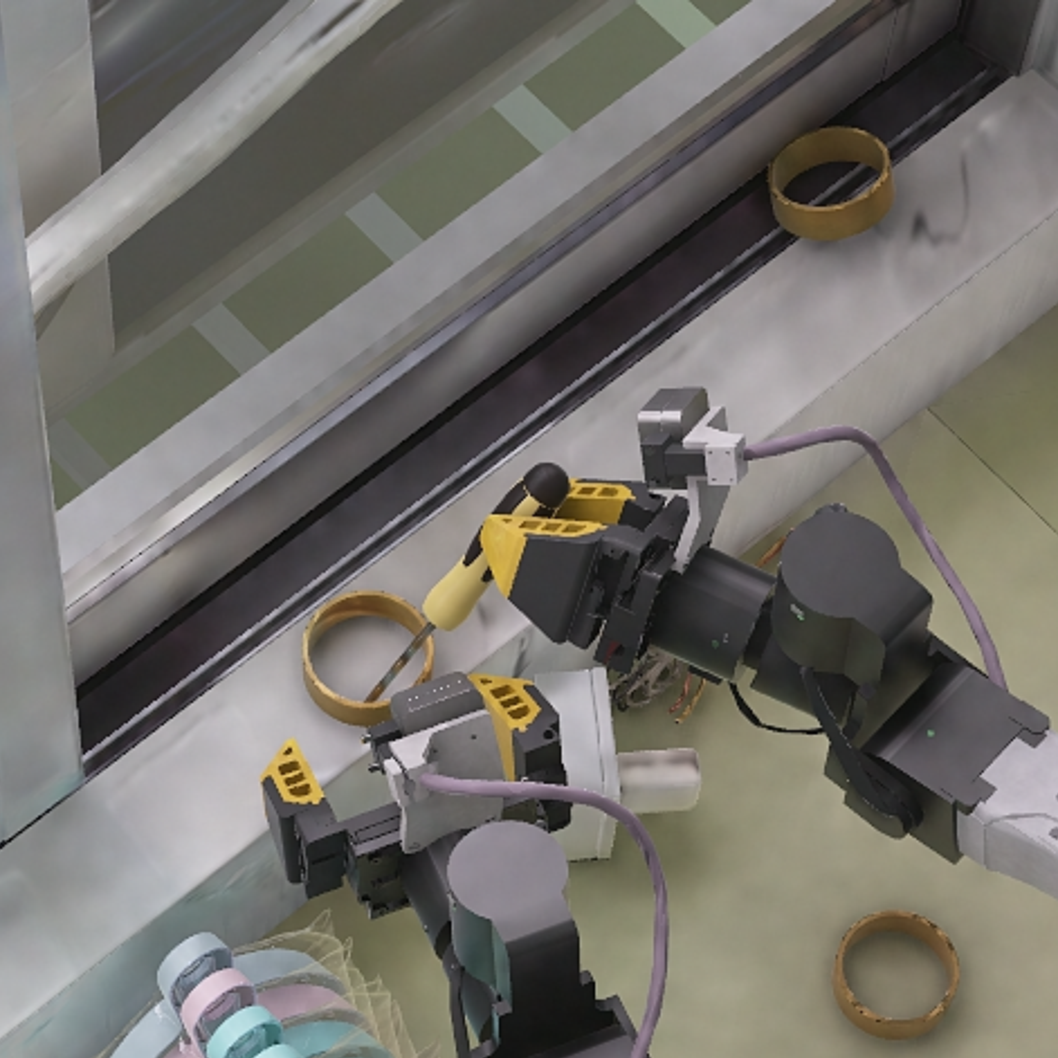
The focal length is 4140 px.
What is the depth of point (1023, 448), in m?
2.382
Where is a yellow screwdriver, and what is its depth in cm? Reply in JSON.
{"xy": [463, 591], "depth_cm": 207.9}
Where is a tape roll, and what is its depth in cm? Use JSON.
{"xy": [331, 701], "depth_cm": 213.1}
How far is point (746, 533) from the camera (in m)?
2.324
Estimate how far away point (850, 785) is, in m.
1.987
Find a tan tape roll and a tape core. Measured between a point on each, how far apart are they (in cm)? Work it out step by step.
Tan tape roll: pixel (814, 153), depth: about 232.0 cm
Tape core: pixel (843, 991), depth: about 220.3 cm
Offset in the image plane: about 45.7 cm
Depth offset = 232.0 - 220.3 = 11.7 cm
Distance = sqrt(offset in the image plane^2 + depth offset^2) = sqrt(45.7^2 + 11.7^2) = 47.2 cm
